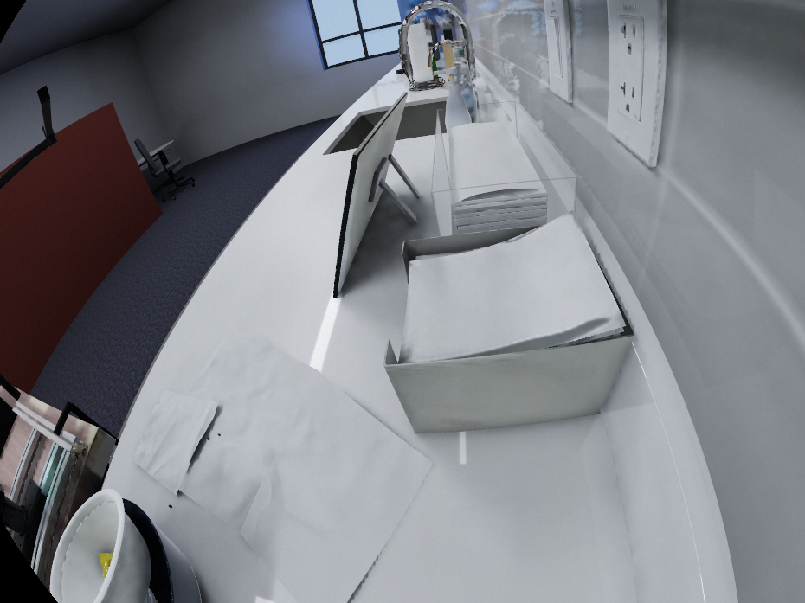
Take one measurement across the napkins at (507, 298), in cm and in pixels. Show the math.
Physical size ≈ 15.6 cm
Opposite edges: (403, 332), (600, 269)
Size in the image = √((600 - 403)² + (332 - 269)²) = 207 px
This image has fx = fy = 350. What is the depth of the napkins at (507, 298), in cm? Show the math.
Distance = focal length · physical size / size in the image = 350 · 15.6 / 207 = 26.4 cm
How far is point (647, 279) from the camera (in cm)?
21.4
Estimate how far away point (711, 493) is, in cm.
12.1
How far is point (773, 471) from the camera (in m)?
0.081
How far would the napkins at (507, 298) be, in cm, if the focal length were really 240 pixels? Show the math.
Distance = focal length · physical size / size in the image = 240 · 15.6 / 207 = 18.1 cm
